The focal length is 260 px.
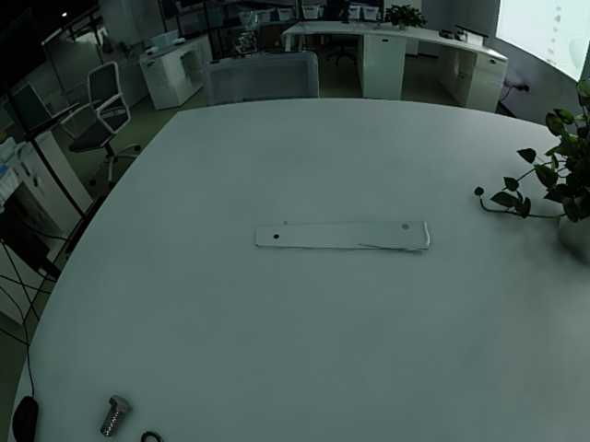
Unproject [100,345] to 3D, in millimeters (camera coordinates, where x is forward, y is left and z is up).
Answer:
(310, 315, -203)

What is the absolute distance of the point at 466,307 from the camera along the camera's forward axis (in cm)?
31.6

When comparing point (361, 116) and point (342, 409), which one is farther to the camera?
point (361, 116)

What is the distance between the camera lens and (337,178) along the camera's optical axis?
52.4 centimetres

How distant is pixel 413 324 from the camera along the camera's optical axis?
1.027ft

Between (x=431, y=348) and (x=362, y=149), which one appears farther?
(x=362, y=149)

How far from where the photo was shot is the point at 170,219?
486 millimetres

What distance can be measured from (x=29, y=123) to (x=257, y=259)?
1674mm

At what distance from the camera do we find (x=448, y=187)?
484mm

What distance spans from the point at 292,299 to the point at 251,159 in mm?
360

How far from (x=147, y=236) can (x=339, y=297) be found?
0.378m

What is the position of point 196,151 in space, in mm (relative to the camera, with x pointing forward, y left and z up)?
(649, 261, 185)

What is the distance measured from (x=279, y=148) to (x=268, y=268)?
0.330 m

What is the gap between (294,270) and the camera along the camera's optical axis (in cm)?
39.0

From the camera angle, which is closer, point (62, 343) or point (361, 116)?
point (62, 343)

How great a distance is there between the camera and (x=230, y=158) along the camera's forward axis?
0.606 metres

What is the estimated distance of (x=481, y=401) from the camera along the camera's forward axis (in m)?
0.221
